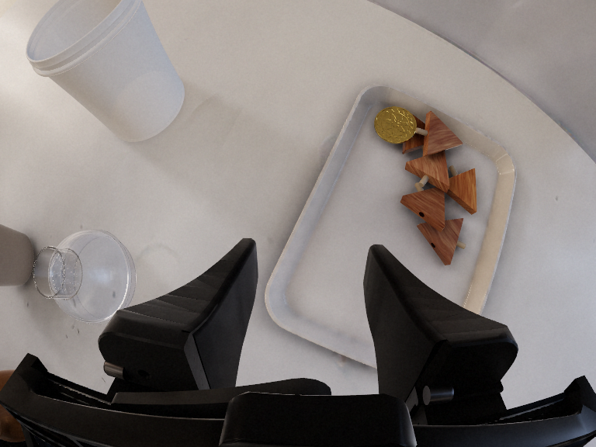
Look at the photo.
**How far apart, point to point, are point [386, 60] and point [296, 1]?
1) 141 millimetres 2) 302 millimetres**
1

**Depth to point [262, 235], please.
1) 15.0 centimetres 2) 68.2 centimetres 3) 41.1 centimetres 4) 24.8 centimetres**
4

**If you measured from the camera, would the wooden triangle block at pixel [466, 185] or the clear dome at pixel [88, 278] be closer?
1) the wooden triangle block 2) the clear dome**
2

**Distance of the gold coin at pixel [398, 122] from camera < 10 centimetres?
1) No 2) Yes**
1

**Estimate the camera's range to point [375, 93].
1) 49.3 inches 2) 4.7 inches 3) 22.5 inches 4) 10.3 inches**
4

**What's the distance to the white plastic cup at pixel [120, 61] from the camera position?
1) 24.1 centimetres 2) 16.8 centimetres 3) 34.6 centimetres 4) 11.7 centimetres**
2

